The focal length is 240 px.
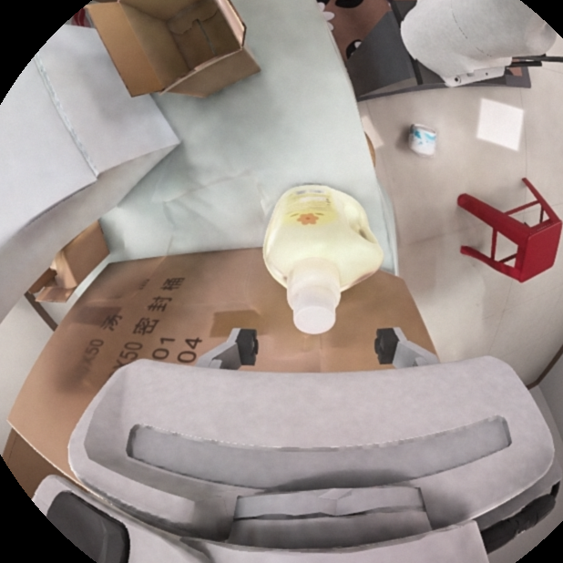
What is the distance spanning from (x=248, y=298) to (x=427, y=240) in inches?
38.49

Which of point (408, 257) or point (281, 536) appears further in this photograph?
point (408, 257)

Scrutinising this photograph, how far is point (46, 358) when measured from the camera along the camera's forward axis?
30.3 cm

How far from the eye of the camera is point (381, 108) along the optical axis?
67.4 cm

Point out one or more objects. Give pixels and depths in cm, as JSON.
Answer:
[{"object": "red stool", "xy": [531, 250], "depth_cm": 55.1}, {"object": "small open brown box", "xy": [164, 45], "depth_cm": 21.8}, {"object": "yellow plastic jug", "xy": [331, 218], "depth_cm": 29.5}]

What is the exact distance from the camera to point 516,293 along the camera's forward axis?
3.659ft

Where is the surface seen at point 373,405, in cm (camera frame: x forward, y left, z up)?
(7.7, -3.3, -4.7)

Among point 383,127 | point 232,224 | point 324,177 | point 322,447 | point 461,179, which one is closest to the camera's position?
point 322,447

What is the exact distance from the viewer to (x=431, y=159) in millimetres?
758

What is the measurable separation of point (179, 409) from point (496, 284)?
1.709 metres

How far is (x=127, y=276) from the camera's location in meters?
0.485

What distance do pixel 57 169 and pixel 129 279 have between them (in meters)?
0.349

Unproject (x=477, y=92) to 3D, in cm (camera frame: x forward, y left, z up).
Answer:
(52.5, -76.4, 77.5)

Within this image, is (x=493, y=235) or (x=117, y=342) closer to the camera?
(x=117, y=342)

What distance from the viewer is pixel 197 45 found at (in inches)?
10.19

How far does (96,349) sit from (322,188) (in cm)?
47.7

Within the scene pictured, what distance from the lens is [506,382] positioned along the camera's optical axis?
0.069 metres

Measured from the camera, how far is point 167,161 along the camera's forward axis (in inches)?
15.79
